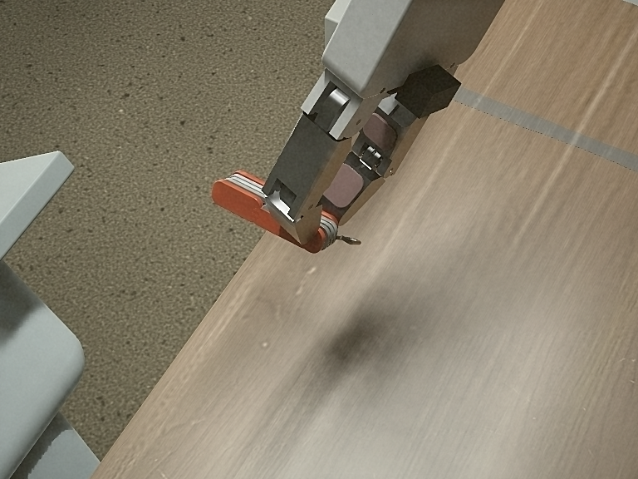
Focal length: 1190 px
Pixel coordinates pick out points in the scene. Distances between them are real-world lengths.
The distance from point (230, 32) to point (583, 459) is 1.792 m.
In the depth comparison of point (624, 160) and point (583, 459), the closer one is point (583, 459).
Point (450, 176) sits 1.187 m from the camera.
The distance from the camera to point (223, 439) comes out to 1.018 m.
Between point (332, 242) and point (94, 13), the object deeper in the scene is point (94, 13).
